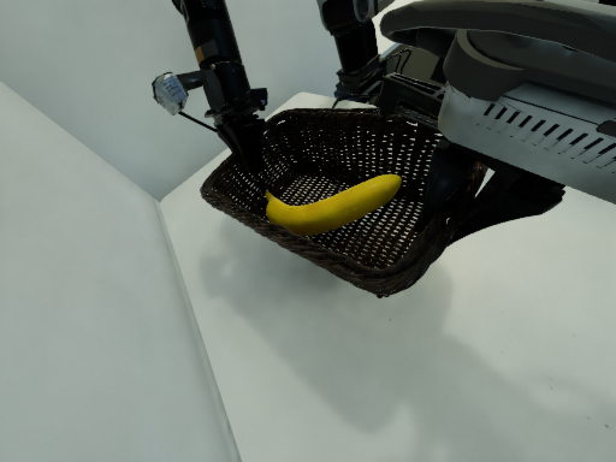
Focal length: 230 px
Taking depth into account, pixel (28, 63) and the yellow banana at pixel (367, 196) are 30 in apart.
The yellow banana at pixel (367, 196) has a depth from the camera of 10 in.
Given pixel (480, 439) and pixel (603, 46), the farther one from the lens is pixel (480, 439).
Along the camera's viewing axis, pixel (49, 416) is 6 in out.
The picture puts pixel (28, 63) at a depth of 19 in.
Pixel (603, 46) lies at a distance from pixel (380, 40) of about 51 in.
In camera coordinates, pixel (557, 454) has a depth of 7 in.
